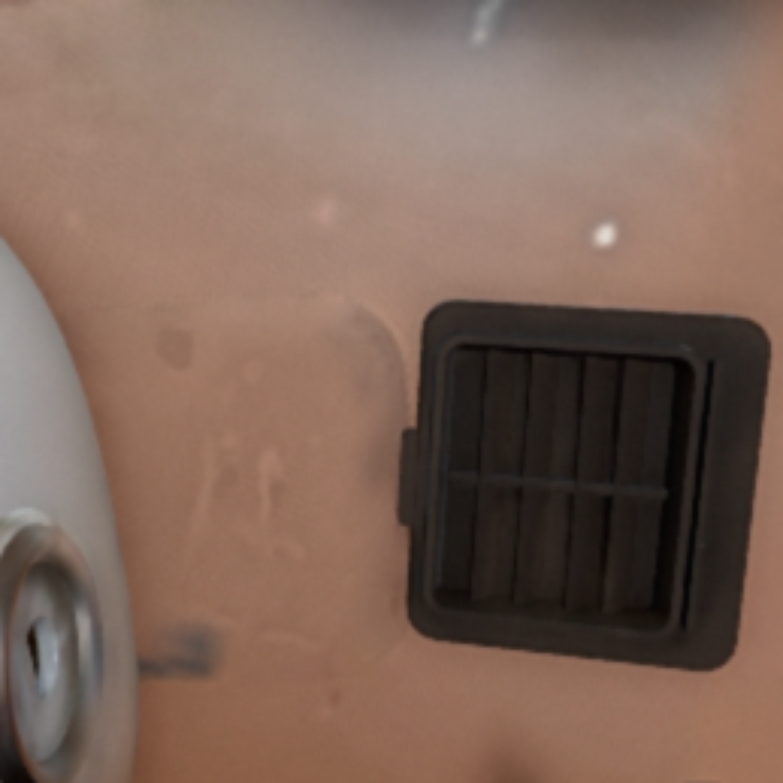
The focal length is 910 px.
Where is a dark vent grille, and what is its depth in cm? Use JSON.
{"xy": [551, 545], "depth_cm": 20.3}
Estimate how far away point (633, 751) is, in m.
0.207
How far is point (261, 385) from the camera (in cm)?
20.9
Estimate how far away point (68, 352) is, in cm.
21.2
